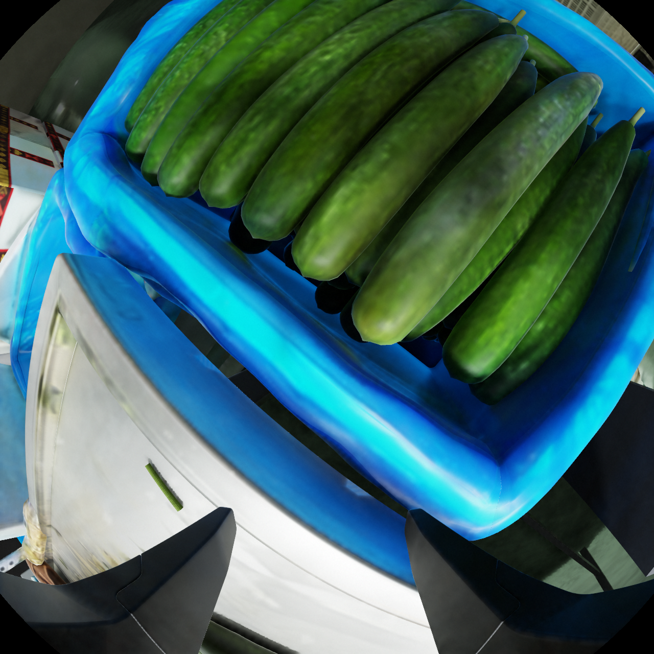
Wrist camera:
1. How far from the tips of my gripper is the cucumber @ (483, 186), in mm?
146
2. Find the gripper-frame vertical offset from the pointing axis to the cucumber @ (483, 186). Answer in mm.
up: 121
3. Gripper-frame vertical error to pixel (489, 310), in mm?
up: 66
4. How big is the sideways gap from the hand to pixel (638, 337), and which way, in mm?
right: 161
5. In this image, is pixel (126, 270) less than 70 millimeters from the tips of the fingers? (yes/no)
no
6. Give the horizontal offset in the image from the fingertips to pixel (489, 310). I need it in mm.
right: 89
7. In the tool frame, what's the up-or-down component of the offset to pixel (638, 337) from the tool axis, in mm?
up: 55
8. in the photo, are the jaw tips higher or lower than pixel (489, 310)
lower
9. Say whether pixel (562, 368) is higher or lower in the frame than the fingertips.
higher
